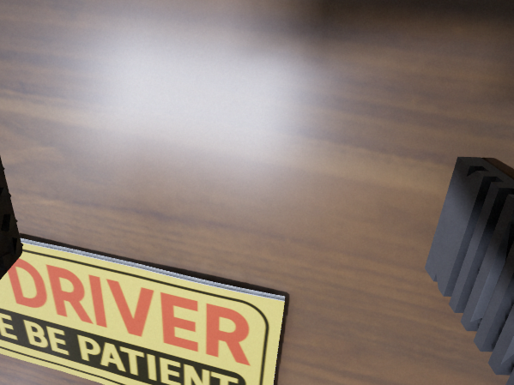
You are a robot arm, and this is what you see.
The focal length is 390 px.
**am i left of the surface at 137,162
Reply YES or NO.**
NO

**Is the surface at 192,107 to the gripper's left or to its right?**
From what I can see, left.

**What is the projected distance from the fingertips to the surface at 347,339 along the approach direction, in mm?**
About 67 millimeters along the axis.

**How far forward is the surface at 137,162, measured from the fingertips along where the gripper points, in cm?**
9.1 centimeters forward.

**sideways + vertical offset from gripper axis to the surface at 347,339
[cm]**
To line the gripper up with the surface at 347,339 in its own frame, it should move 5.0 centimeters to the right and 10.7 centimeters down.

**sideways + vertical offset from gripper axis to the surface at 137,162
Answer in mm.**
Move the gripper 43 millimeters to the left and 29 millimeters down.

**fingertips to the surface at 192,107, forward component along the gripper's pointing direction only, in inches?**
That'd be 3.3 inches.

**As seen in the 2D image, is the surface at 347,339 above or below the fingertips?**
In the 2D image, the surface at 347,339 is below the fingertips.

